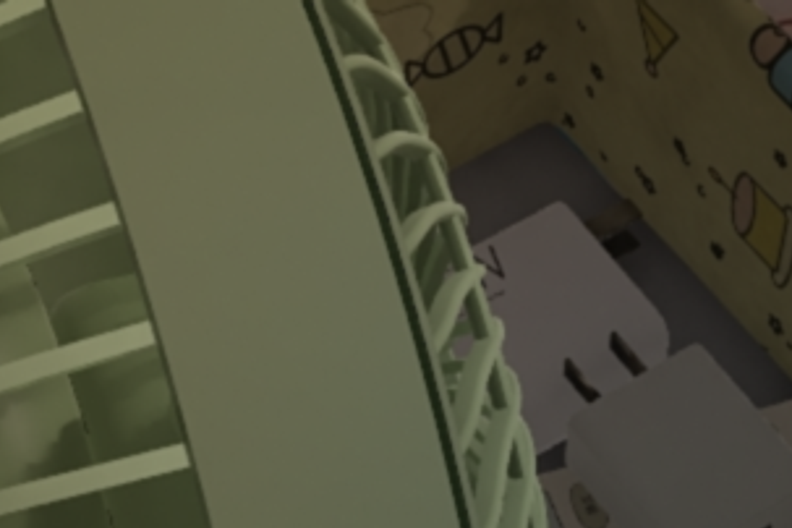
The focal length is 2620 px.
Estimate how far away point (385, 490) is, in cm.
26.8
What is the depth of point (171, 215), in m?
0.262
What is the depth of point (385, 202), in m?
0.271
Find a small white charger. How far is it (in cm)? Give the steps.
Location: (628, 448)
Endpoints: (603, 509), (743, 394)
Size in the image = √((743 - 603)² + (509 - 394)²) = 181 px
Real size ≈ 4.1 cm
Depth = focal length × real size / size in the image = 2620 × 4.1 / 181 = 59.3 cm
